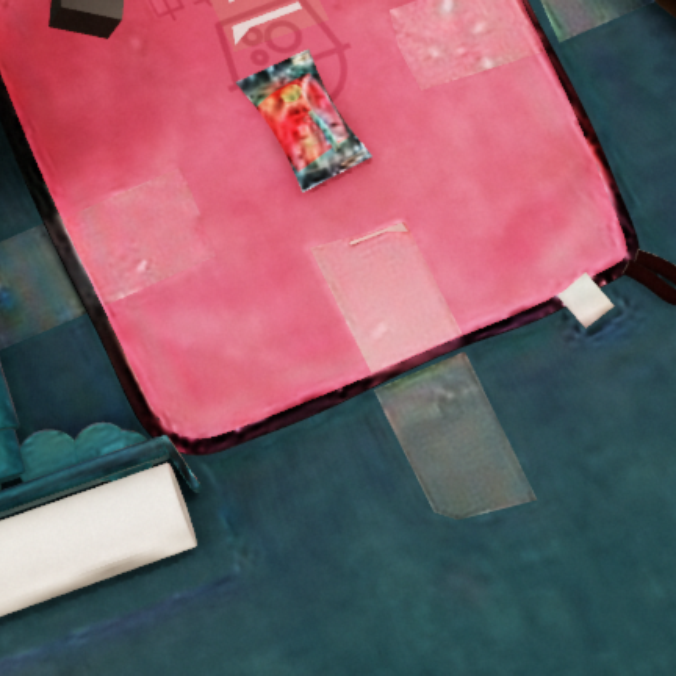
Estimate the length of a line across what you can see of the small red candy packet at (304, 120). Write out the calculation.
Physical span: about 7.1 cm
Opposite edges: (272, 65), (336, 175)
Span in the image = sqrt((336 - 272)^2 + (175 - 65)^2) = 127 px
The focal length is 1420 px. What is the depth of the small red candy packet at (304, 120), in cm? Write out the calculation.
Depth = focal length * physical span / span in the image = 1420 * 7.1 / 127 = 79.4 cm
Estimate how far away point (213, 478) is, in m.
0.74
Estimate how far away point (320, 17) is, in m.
0.78
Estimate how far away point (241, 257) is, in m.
0.75
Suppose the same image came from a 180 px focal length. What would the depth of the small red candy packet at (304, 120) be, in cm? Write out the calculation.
Depth = focal length * physical span / span in the image = 180 * 7.1 / 127 = 10.1 cm
